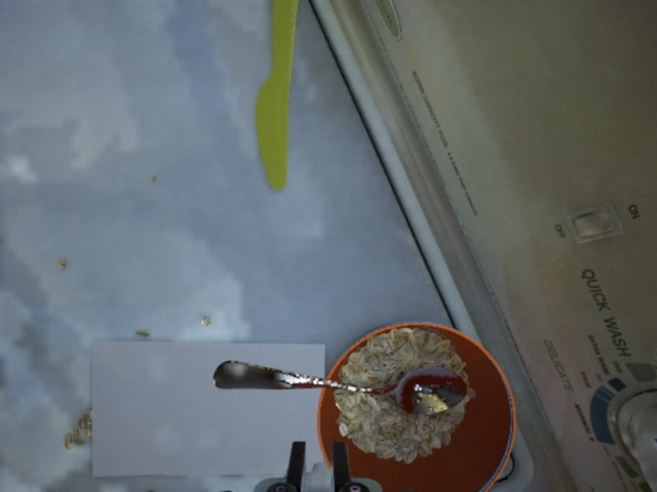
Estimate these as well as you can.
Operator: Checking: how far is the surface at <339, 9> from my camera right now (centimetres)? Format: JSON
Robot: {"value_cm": 28.4}
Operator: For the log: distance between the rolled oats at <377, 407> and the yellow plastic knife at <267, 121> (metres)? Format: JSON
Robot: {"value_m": 0.214}
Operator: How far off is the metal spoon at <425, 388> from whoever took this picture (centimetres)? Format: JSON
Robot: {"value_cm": 26.6}
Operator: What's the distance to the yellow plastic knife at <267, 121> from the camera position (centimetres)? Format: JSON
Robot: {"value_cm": 27.8}
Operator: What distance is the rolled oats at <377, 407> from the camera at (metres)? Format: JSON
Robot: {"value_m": 0.262}
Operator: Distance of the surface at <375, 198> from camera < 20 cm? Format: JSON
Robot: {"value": false}
